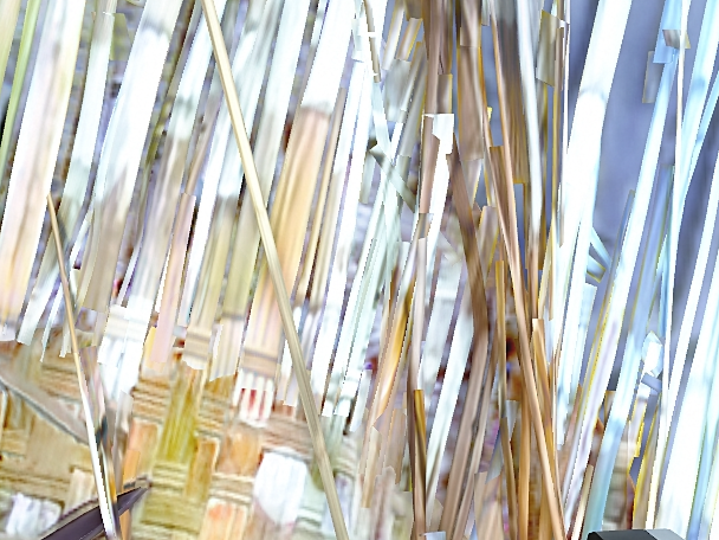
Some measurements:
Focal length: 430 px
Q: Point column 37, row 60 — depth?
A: Close to 317mm.
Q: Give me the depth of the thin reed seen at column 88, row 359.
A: Depth: 299mm.
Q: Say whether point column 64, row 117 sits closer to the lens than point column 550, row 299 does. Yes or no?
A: no
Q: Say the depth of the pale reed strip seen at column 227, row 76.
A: About 306mm.
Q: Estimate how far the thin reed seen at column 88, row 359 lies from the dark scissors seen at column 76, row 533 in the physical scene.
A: Looks like 118mm.
